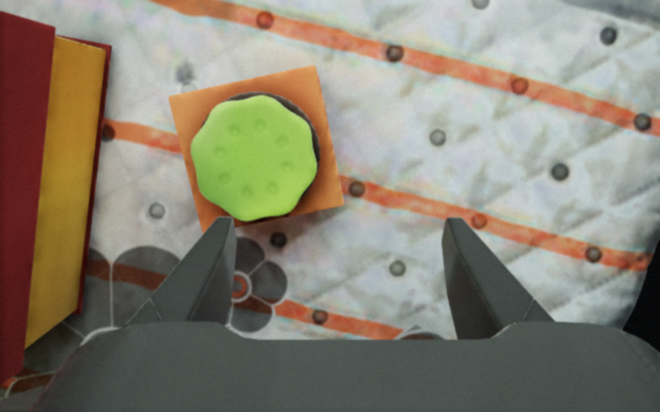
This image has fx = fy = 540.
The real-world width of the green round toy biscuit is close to 4cm.
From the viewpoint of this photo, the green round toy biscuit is 19cm away.
